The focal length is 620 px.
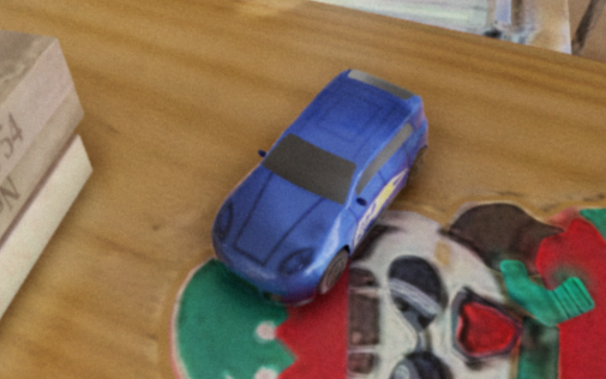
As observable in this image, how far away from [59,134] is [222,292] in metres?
0.059

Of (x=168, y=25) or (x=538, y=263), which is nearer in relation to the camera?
(x=538, y=263)

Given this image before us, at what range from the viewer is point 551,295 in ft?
0.481

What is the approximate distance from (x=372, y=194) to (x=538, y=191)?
50mm

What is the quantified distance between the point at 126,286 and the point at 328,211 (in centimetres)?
5.3

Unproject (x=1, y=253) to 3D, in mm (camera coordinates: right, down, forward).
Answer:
(-69, 15, 138)

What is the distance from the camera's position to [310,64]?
205 millimetres

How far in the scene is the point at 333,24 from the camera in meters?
0.219

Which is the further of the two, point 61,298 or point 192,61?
point 192,61

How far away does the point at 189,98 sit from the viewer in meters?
0.194

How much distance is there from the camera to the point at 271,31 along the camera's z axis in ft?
0.711

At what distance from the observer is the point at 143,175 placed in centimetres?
17.2

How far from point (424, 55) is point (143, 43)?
0.096 metres

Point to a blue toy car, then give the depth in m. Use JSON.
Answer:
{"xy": [348, 166], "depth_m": 0.143}

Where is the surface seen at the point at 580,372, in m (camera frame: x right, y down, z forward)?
(0.059, 0.039, 0.134)

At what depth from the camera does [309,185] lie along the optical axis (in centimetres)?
14.2

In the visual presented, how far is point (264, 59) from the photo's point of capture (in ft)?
0.678

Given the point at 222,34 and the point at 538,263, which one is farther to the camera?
the point at 222,34
